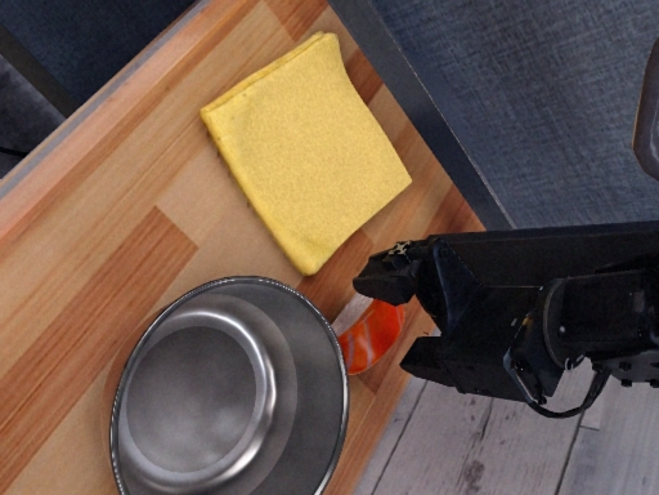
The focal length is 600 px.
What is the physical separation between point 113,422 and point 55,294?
0.217 feet

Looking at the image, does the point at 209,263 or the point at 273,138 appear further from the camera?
the point at 273,138

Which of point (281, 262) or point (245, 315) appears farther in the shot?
point (281, 262)

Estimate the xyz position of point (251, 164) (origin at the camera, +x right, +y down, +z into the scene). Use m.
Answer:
(-0.040, -0.043, 0.309)

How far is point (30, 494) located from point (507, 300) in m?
0.21

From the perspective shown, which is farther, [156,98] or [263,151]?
[263,151]

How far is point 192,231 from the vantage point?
29.2 cm

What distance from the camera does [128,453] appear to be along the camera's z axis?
0.26 meters

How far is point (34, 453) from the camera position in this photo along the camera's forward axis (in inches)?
9.44

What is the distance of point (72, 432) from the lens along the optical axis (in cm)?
25.0

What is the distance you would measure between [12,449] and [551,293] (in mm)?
225

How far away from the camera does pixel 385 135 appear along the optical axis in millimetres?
372

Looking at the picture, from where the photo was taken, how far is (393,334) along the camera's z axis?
1.117ft

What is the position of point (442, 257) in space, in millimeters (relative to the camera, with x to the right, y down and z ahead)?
(51, 4, 270)

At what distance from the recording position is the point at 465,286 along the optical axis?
28.1cm

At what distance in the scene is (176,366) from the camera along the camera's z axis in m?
0.28

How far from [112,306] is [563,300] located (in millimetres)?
195
